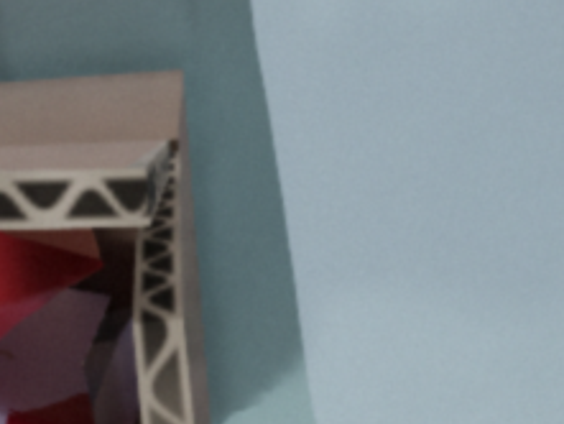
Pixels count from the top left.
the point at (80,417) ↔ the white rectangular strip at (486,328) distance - 0.134 m
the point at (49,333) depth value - 0.219 m
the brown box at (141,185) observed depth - 0.057 m
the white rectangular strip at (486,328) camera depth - 0.269 m
